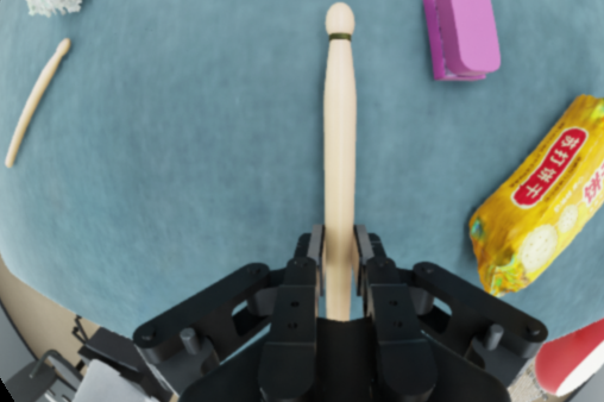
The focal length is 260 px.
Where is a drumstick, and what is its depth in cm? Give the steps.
Pixel: (341, 130)
Opposite edges: (324, 161), (355, 161)
Size in pixels = 355 − 324 = 31 px
Physical size ≈ 1.5 cm
Distance from the camera = focal length × physical size / size in pixels = 260 × 1.5 / 31 = 12.6 cm
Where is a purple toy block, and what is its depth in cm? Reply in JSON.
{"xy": [465, 39], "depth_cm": 11.5}
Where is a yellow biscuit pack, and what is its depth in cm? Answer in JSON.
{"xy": [585, 130], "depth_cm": 12.5}
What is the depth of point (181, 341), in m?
0.061
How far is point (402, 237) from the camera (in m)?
0.192
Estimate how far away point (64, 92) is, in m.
0.153
